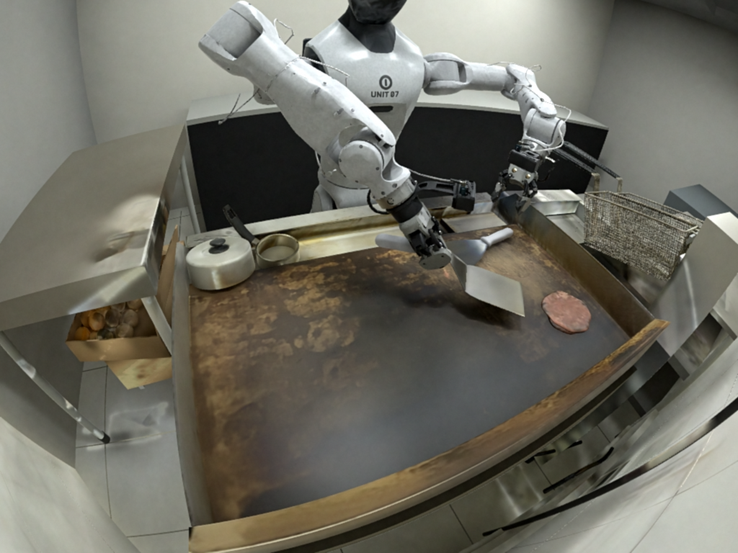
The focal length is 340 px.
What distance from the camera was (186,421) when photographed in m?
0.39

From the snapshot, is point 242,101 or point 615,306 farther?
point 242,101

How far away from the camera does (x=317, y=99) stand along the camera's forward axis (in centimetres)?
45.3

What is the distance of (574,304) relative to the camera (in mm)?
685

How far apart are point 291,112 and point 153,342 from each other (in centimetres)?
85.1

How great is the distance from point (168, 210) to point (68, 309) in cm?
47.6

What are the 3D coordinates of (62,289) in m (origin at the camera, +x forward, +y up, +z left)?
(0.573, -0.032, 0.738)

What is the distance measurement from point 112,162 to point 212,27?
3.548 ft

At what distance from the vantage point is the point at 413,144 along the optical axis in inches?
85.73

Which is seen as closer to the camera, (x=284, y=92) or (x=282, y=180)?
(x=284, y=92)

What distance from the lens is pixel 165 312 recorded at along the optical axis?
3.219ft

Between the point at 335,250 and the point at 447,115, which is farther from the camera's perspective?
the point at 447,115

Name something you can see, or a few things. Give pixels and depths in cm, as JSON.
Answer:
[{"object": "wire fryer basket", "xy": [556, 150], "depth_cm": 93.0}, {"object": "larger pink raw burger patty", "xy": [558, 307], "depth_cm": 67.4}, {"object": "black handled saucepan", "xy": [236, 222], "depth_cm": 74.0}, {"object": "lidded pot", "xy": [210, 257], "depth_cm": 64.6}, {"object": "white handled metal spatula", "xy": [474, 282], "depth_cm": 65.0}]

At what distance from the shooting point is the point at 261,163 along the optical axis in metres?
1.84

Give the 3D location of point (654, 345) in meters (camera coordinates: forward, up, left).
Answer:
(0.626, -0.174, -0.721)

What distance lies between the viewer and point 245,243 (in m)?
0.70

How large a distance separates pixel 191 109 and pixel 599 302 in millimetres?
2193

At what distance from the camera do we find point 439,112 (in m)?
2.08
